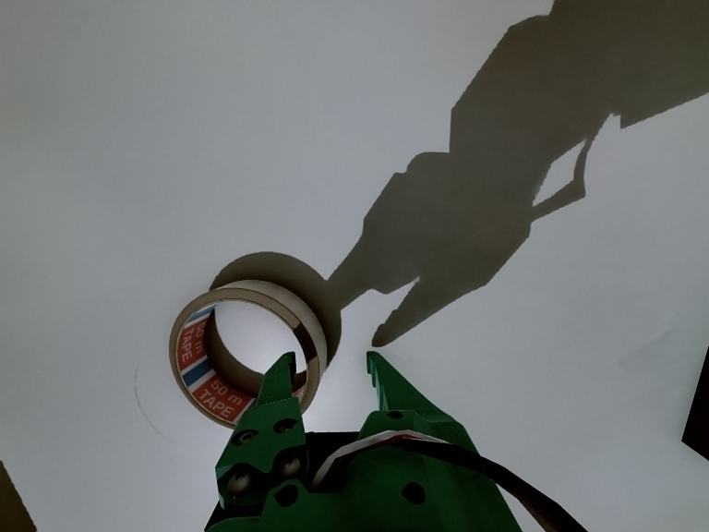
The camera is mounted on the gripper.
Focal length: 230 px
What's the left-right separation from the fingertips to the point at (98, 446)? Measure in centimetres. Left 19.7 cm
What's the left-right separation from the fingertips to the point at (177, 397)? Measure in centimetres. Left 12.2 cm
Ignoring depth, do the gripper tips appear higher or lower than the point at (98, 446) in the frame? Higher
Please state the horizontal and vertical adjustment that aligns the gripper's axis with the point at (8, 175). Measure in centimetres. Left 21.9 cm, up 11.0 cm
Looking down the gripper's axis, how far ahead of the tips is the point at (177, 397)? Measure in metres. About 0.021 m
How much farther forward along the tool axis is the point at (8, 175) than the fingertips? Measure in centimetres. About 2.8 cm
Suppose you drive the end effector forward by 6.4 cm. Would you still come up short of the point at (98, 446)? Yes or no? No
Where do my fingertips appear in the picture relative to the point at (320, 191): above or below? Below
